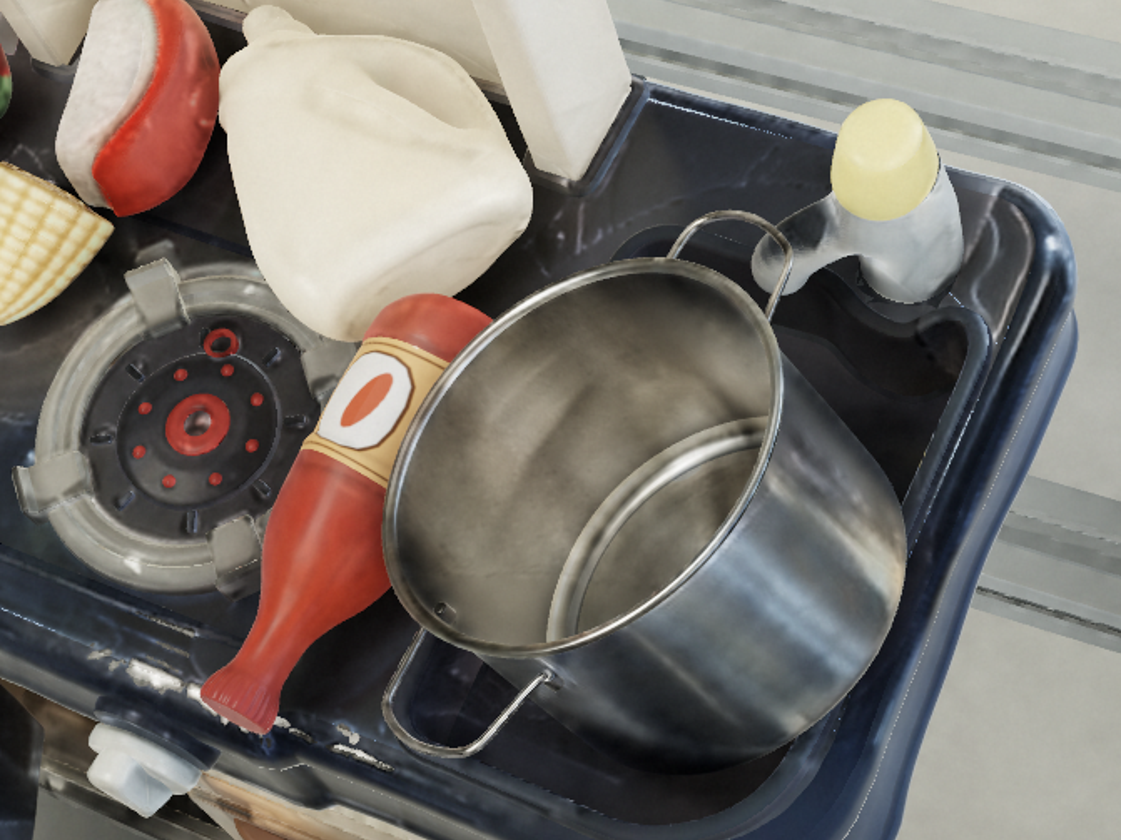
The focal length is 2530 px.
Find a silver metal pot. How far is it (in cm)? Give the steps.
Location: (684, 508)
Opposite edges: (512, 305), (710, 772)
Size in pixels = sqrt((710 - 512)^2 + (772 - 305)^2) = 507 px
Real size: about 11.0 cm
Distance = focal length * real size / size in pixels = 2530 * 11.0 / 507 = 54.9 cm
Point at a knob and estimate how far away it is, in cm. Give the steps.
Location: (132, 759)
Opposite edges: (88, 746), (176, 794)
Size in pixels = sqrt((176 - 88)^2 + (794 - 746)^2) = 100 px
Real size: about 2.4 cm
Distance = focal length * real size / size in pixels = 2530 * 2.4 / 100 = 60.7 cm
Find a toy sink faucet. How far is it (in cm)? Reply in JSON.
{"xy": [918, 258], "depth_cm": 56.7}
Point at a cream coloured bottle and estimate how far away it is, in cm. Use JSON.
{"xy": [398, 211], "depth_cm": 56.9}
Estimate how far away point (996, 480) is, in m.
0.583
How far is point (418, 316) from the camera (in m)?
0.560
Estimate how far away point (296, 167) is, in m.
0.575
